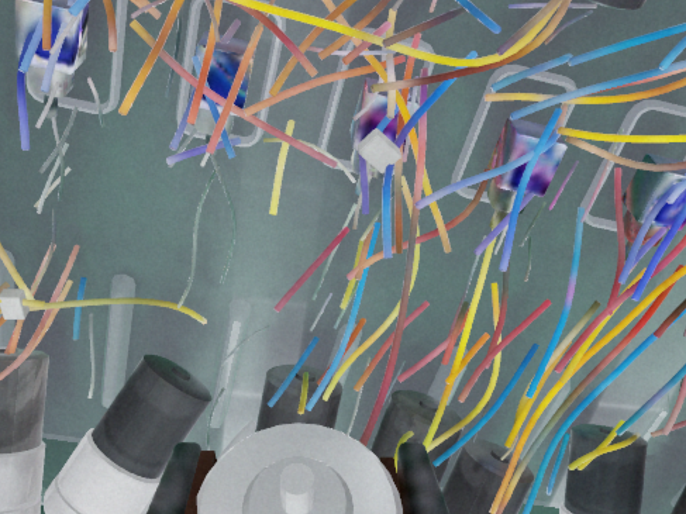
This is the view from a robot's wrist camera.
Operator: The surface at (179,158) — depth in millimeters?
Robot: around 151mm
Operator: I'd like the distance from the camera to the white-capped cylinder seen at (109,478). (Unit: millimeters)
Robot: around 190mm
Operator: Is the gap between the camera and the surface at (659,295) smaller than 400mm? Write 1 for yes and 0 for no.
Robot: 1
